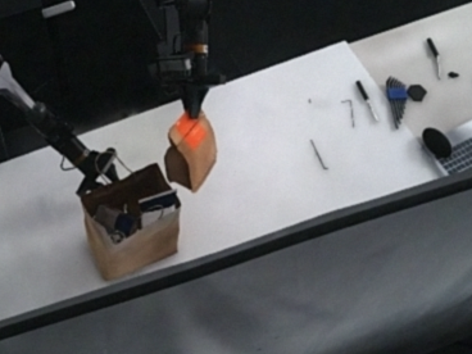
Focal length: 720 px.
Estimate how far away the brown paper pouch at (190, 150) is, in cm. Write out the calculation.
True size ≈ 15.1 cm
Edge pixels: (185, 187), (196, 119)
Size in the image = √((196 - 185)² + (187 - 119)²) = 69 px
Distance from the camera = focal length × true size / size in the image = 720 × 15.1 / 69 = 157.6 cm
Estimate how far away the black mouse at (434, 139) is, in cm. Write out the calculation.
True size ≈ 10.0 cm
Edge pixels: (423, 129), (450, 155)
Size in the image = √((450 - 423)² + (155 - 129)²) = 37 px
Distance from the camera = focal length × true size / size in the image = 720 × 10.0 / 37 = 194.6 cm
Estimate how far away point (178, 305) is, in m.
1.064
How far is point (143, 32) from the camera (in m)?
2.333
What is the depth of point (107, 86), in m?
2.227
